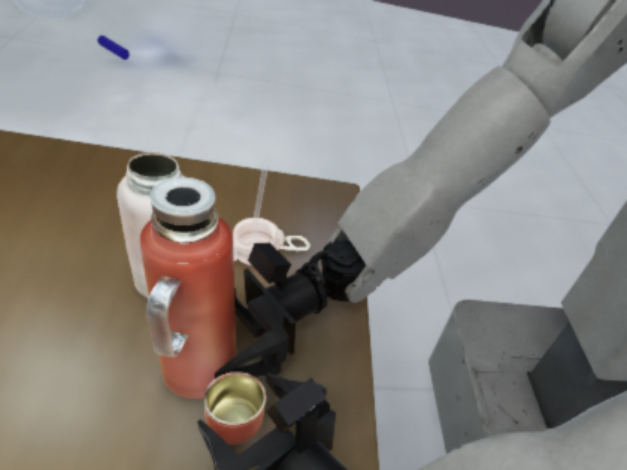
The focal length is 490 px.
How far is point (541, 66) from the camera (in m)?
0.540
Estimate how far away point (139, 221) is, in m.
0.548
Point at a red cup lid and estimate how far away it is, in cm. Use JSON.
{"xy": [227, 411], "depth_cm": 55.3}
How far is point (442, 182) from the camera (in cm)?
58.1
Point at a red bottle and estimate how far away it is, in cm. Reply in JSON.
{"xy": [182, 329], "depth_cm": 46.9}
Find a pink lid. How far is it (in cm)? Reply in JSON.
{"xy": [259, 233], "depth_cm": 74.6}
